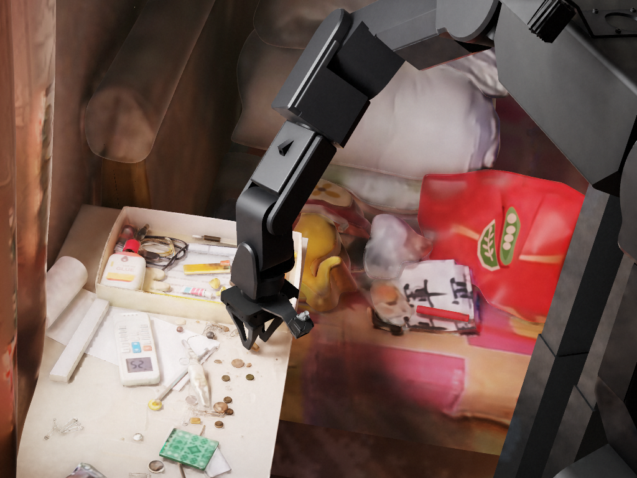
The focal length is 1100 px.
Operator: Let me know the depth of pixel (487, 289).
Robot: 2.32 meters
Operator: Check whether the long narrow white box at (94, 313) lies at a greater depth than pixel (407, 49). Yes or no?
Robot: yes
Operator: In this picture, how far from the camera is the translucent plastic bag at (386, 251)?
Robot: 2.35 meters
